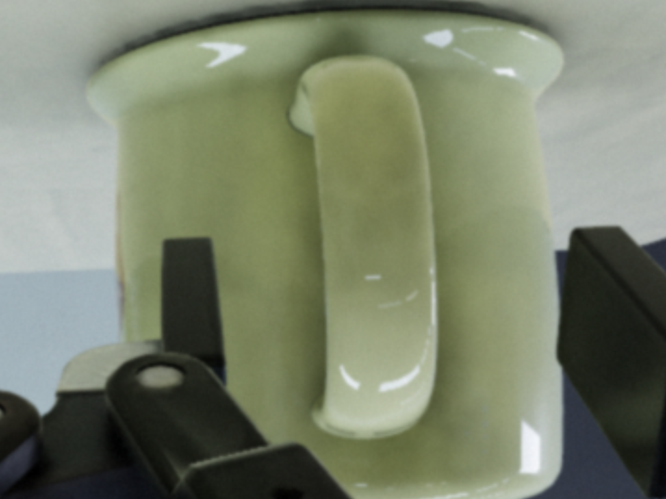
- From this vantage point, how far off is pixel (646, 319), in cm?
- 14.6 centimeters
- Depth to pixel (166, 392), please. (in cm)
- 12.0 centimeters
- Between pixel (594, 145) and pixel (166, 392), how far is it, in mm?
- 250 millimeters
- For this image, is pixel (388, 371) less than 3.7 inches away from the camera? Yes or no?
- no
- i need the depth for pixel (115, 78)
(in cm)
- 22.2 centimeters
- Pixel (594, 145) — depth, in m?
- 0.349 meters
